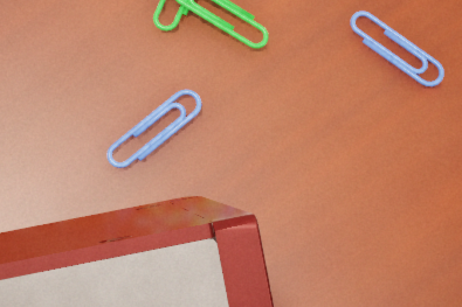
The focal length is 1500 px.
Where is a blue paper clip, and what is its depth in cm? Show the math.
Pixel: (377, 48)
Edge pixels: (351, 17), (441, 81)
Span in pixels = sqrt((441 - 351)**2 + (81 - 17)**2) = 110 px
Real span ~ 2.8 cm
Distance from the camera = focal length * real span / span in pixels = 1500 * 2.8 / 110 = 38.2 cm
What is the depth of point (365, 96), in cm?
37.8
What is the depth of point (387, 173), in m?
0.372
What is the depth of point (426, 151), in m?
0.374
